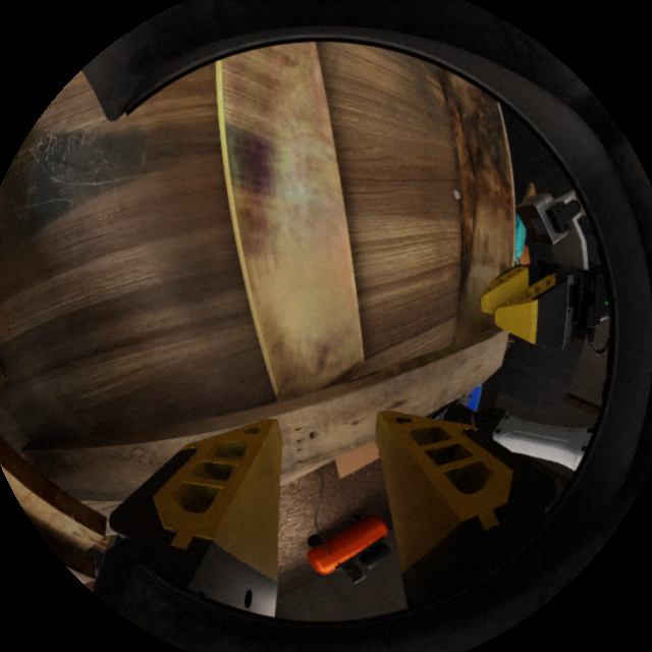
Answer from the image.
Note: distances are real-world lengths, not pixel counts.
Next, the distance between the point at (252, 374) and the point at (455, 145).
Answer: Approx. 46.6 centimeters
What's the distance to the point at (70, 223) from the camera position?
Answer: Approx. 10.3 centimeters
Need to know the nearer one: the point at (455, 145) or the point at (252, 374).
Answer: The point at (252, 374)
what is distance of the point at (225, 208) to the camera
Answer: Approx. 17.4 centimeters
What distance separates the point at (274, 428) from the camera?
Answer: Approx. 8.3 centimeters
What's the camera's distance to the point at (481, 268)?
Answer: Approx. 33.5 centimeters
